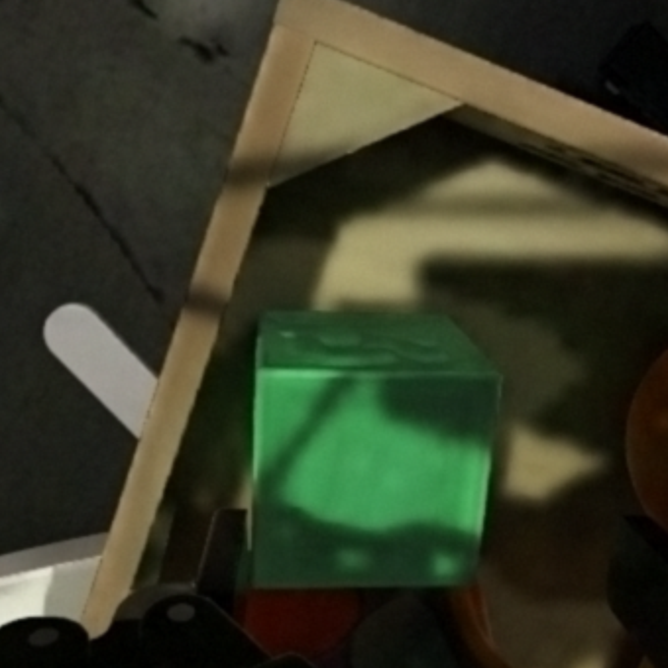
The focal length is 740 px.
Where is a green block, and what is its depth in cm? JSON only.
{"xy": [348, 496], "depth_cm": 16.7}
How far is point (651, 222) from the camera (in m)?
0.205
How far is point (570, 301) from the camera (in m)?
0.210
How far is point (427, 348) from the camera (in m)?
0.177
